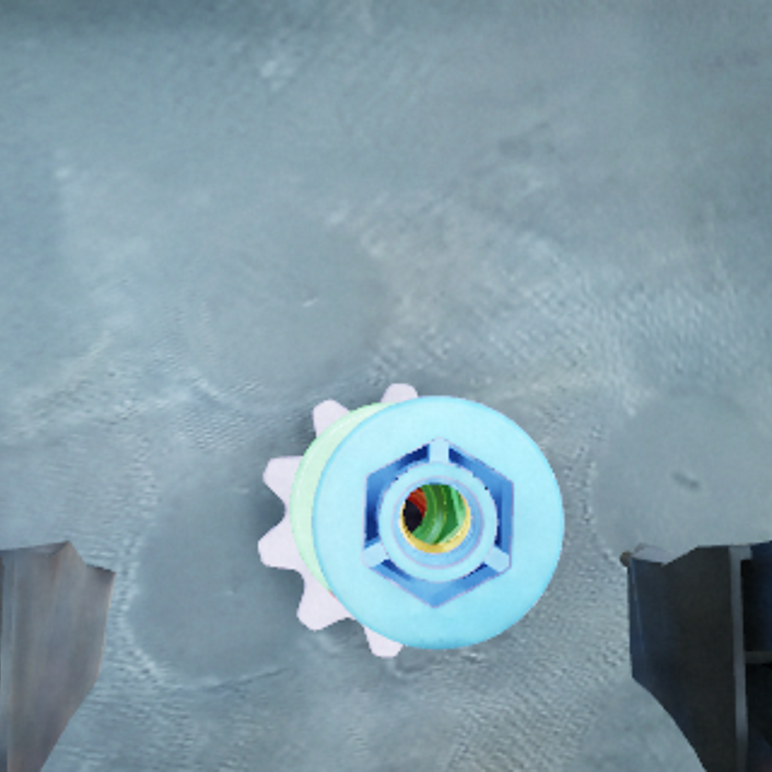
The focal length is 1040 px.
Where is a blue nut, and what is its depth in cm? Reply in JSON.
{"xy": [488, 464], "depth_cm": 14.3}
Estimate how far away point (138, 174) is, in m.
0.220
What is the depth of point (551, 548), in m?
0.142
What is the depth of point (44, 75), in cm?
22.1
